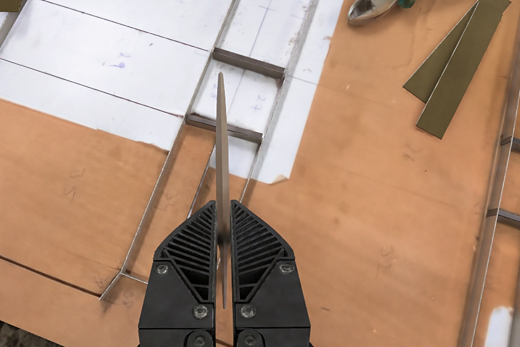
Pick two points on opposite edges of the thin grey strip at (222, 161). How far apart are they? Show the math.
Real size ≈ 13.4 cm
Edge pixels: (221, 72), (224, 309)
Size in the image = √((224 - 221)² + (309 - 72)²) = 237 px
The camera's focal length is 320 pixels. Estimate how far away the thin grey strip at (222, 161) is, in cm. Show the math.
Depth = focal length × real size / size in the image = 320 × 13.4 / 237 = 18.1 cm
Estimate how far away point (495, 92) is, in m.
0.267
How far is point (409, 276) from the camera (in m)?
0.236
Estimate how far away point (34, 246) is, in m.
0.245
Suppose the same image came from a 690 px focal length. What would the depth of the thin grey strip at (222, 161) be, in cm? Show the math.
Depth = focal length × real size / size in the image = 690 × 13.4 / 237 = 39.0 cm
